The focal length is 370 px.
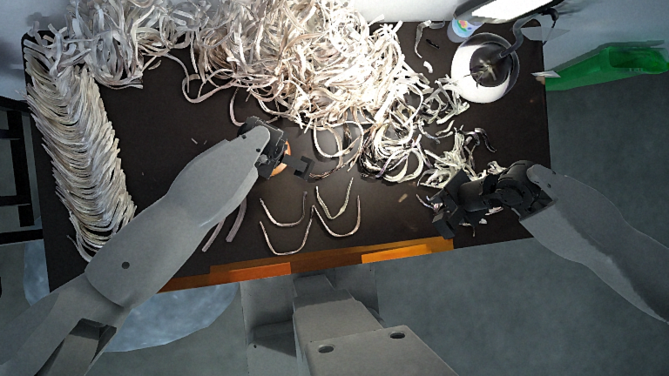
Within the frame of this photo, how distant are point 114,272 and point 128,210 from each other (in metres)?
0.310

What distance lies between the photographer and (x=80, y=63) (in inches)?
30.21

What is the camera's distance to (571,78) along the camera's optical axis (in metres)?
1.549

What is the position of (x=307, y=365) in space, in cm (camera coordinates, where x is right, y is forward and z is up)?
(-4.0, 55.4, -26.6)

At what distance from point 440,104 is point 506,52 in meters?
0.191

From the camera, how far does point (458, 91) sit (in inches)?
35.66

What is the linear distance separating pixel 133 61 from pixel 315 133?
40.8 centimetres

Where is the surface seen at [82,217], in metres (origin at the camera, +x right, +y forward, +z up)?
(-0.525, 0.768, -0.061)

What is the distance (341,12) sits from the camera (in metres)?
0.777

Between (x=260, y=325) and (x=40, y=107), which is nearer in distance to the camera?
(x=40, y=107)

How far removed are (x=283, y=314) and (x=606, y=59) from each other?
1505mm

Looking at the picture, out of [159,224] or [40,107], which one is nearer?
[159,224]

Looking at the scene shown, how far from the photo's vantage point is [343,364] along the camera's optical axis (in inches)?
20.77

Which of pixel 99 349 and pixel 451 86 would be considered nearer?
pixel 99 349

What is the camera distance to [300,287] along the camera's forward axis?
1223 millimetres

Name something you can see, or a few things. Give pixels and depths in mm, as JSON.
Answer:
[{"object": "green container", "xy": [645, 60], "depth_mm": 1458}]

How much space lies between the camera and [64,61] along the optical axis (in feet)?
2.418

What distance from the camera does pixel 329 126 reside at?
0.866 meters
